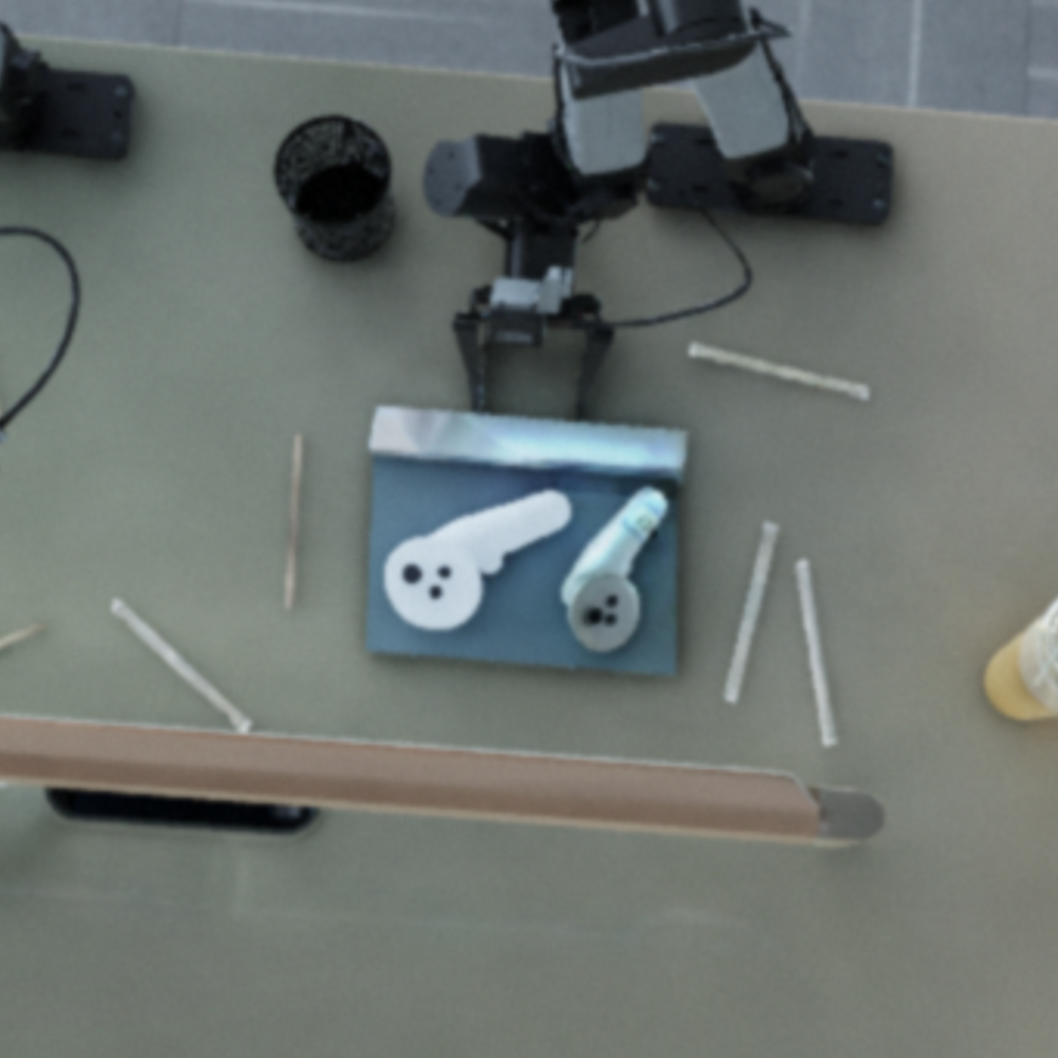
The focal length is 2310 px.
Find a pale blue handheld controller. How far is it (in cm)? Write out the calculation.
Location: (600, 603)
Endpoints: (589, 647), (624, 505)
Apparent span = √((624 - 589)² + (647 - 505)²) = 146 px
Physical span ≈ 11.7 cm
Distance = focal length × physical span / apparent span = 2310 × 11.7 / 146 = 185.1 cm
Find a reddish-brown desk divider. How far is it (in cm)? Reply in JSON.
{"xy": [662, 795], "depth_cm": 161.9}
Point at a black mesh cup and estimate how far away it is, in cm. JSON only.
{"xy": [324, 200], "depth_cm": 187.2}
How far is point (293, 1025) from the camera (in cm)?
173.8
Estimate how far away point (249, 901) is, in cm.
175.6
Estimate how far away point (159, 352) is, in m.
1.841
